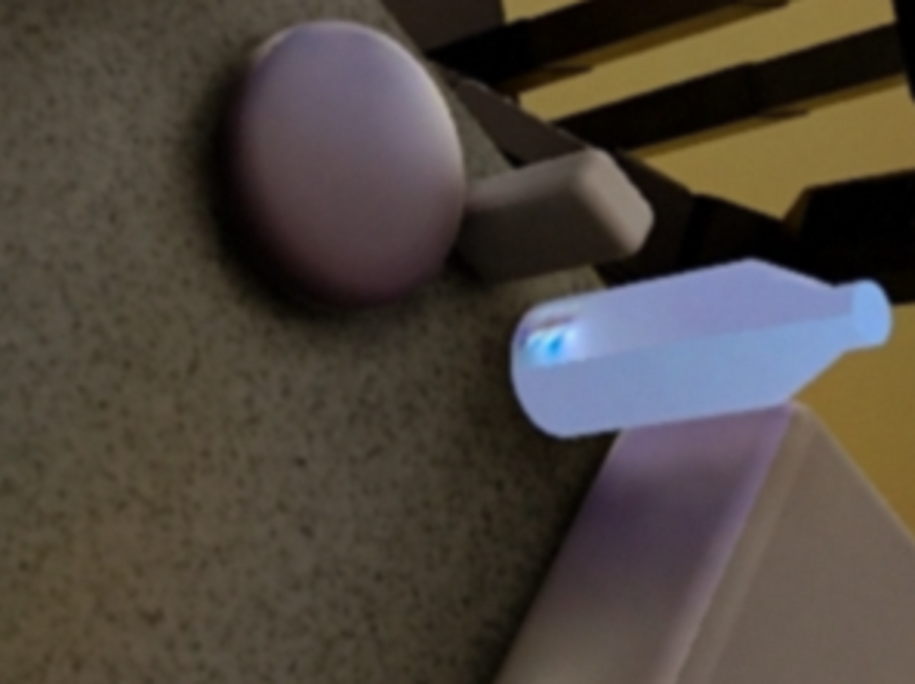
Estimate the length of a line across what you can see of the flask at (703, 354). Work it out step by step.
Real size ≈ 8.4 cm
Edges: (687, 272), (715, 415)
Size in the image = sqrt((715 - 687)^2 + (415 - 272)^2) = 146 px
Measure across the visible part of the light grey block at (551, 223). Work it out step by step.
Real size ≈ 6.7 cm
Edges: (536, 163), (563, 270)
Size in the image = sqrt((563 - 536)^2 + (270 - 163)^2) = 110 px
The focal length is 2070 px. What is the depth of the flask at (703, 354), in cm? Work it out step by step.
Depth = focal length * real size / size in the image = 2070 * 8.4 / 146 = 119.1 cm
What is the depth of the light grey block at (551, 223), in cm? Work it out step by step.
Depth = focal length * real size / size in the image = 2070 * 6.7 / 110 = 126.1 cm
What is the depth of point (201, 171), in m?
1.152
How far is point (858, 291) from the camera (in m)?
1.143
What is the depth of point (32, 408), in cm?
104.4
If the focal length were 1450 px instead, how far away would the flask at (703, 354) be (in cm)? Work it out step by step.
Depth = focal length * real size / size in the image = 1450 * 8.4 / 146 = 83.4 cm
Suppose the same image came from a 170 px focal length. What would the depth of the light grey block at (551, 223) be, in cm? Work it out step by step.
Depth = focal length * real size / size in the image = 170 * 6.7 / 110 = 10.4 cm
